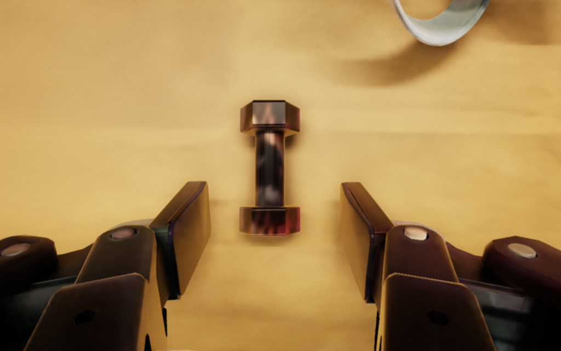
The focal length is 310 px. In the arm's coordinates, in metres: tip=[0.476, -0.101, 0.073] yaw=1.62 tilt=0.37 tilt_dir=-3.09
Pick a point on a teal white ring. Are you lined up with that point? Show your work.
Teal white ring: pixel (458, 11)
Spot straight below the gripper: (274, 204)
Gap right in the picture ≈ 0.073 m
Gap up in the picture ≈ 0.077 m
Picture right, in the arm's axes = (cos(yaw), sin(yaw)) = (cos(1.62), sin(1.62)) = (-0.049, 0.999)
Picture up, in the arm's axes = (-sin(yaw), cos(yaw)) = (-0.999, -0.049)
Move = gap right * picture right + gap up * picture up = 0.073 * (-0.049, 0.999) + 0.077 * (-0.999, -0.049) = (-0.081, 0.069) m
Goal = tip + move = (0.476, -0.101) + (-0.081, 0.069) = (0.395, -0.032) m
Distance to move = sqrt((-0.081)^2 + 0.069^2) = 0.106 m
Lined up (within 0.02 m)? 0.106 >= 0.02, so no
